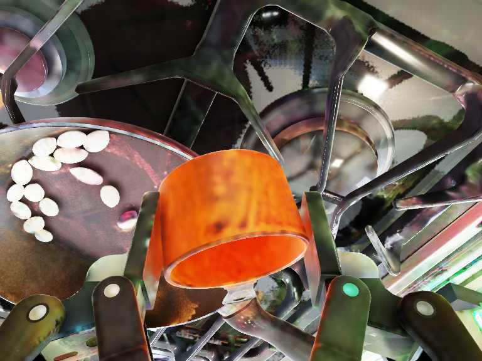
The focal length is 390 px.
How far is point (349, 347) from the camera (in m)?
0.097
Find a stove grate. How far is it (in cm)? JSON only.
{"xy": [209, 64], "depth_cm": 22.4}
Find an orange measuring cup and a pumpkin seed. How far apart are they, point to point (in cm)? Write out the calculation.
Orange measuring cup: at (230, 194), depth ≈ 12.4 cm
Pumpkin seed: at (31, 192), depth ≈ 26.0 cm
Offset across the image ≈ 13.7 cm
Depth offset = 26.0 - 12.4 = 13.6 cm
Straight-line distance = √(offset across the image² + depth offset²) = √(13.7² + 13.6²) = 19.3 cm
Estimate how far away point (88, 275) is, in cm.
12.0
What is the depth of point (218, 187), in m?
0.125
